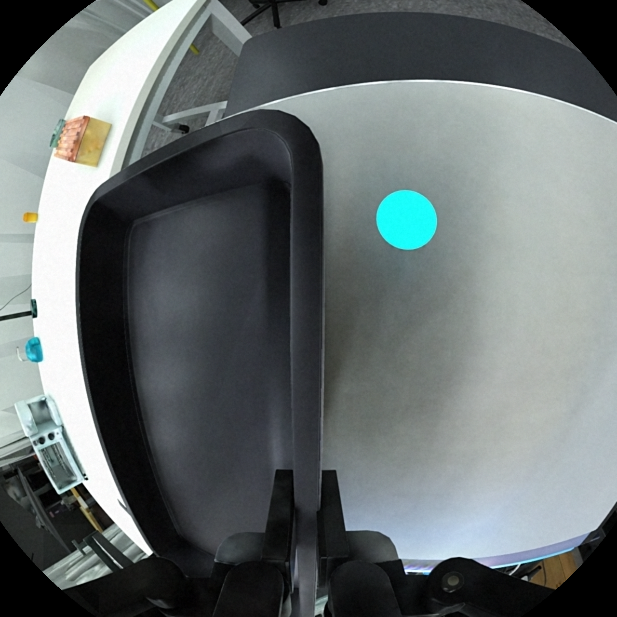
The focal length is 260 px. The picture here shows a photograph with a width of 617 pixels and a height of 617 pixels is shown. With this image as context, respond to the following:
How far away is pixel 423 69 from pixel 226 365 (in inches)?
12.58

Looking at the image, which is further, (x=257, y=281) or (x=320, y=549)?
(x=257, y=281)

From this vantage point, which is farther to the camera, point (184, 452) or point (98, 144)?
point (98, 144)

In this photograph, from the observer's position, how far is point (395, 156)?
86 mm

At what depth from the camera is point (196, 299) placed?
0.300ft

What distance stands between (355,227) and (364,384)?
6.3cm

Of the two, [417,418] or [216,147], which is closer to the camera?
[216,147]

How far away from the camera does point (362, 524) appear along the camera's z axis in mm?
110

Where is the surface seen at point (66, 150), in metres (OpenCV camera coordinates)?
(-0.496, -0.325, 0.288)

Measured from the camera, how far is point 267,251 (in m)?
0.08

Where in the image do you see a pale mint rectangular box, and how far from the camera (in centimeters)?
[61, 456], 75.1 centimeters

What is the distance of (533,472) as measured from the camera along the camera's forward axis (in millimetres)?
75

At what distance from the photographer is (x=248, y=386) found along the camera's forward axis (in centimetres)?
8.7

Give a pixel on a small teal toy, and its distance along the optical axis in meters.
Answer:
(35,347), 0.648 meters

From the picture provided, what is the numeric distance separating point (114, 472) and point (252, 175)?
0.521 feet

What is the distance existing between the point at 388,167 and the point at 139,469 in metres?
0.20

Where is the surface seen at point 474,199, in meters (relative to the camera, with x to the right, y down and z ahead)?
(0.063, -0.041, 0.077)

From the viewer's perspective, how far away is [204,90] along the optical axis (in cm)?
114.2

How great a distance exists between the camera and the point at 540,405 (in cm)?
7.4
